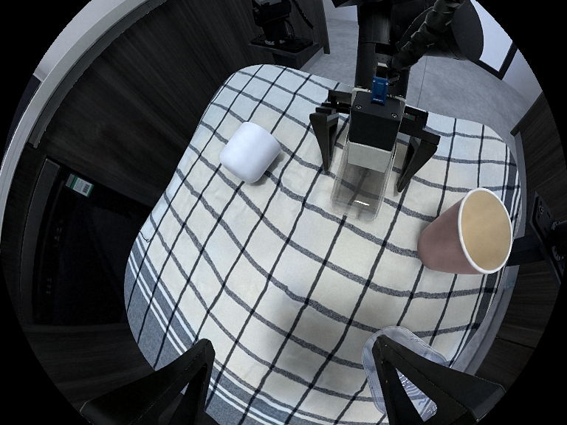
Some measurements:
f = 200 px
In gripper-forward terms, how far away is the white cup seen at x=241, y=153 from the tips? Roughly is fine. 17 cm
Advance the TCP 58 cm along its approach direction: would it remain short of point x=211, y=150? no
Aligning with the white cup seen at x=241, y=153. Lateral correction? Vertical correction? Roughly is fine. 6 cm left, 11 cm up
how far till the fingertips are even with the pink cup seen at x=449, y=255
Roughly is fine. 4 cm
Whether the pink cup seen at x=449, y=255 is to the gripper's right. yes
Is point x=211, y=150 sitting left or right of the fingertips? left
